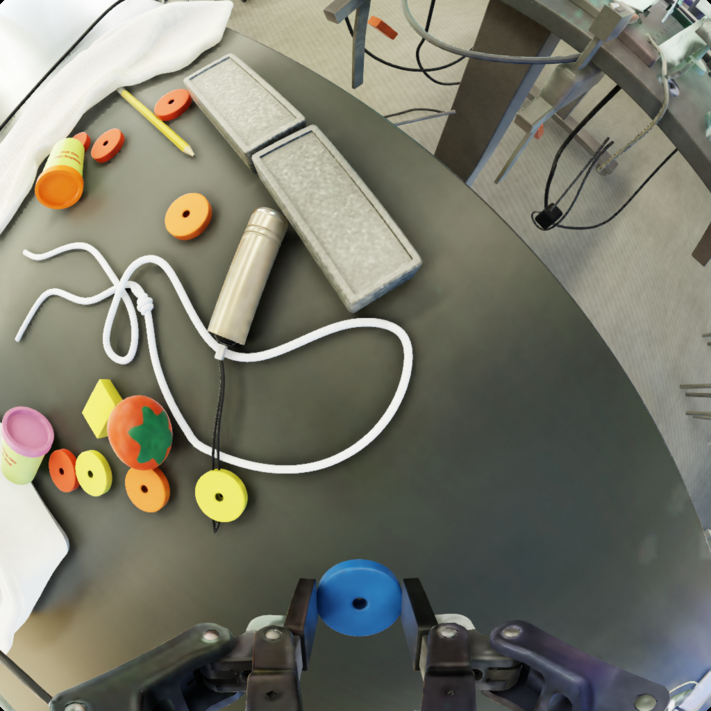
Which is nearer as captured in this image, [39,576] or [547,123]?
[39,576]

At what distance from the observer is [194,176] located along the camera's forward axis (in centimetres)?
22.3

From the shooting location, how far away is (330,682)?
19.7cm

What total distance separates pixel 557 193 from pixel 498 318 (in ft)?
3.735

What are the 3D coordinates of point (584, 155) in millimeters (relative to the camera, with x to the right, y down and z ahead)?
(925, -804, 1007)

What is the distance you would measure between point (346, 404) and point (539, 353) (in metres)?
0.137

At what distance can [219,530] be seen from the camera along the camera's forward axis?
0.676 ft

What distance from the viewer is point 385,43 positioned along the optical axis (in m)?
1.035

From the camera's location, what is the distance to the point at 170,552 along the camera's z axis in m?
0.204

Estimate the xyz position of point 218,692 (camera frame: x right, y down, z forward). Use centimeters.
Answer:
(-4.2, 10.2, 6.2)

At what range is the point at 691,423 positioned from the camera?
0.939 m

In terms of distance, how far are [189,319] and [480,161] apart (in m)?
0.512

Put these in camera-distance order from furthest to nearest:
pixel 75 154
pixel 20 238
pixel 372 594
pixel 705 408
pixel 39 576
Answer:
pixel 705 408
pixel 20 238
pixel 75 154
pixel 39 576
pixel 372 594

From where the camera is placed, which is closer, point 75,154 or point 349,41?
point 75,154

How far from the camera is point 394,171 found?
0.734ft

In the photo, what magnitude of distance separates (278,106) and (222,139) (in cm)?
5.8

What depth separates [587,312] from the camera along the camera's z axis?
96.2cm

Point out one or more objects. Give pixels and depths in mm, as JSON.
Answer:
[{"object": "small orange disc", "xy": [141, 485], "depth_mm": 198}, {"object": "white cord", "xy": [121, 290], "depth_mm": 204}, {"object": "whiteboard eraser", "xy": [245, 122], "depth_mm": 198}, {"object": "small blue disc", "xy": [383, 607], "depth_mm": 114}, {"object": "metal cylinder", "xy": [262, 238], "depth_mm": 194}, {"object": "cream cloth", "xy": [129, 55], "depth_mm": 199}]
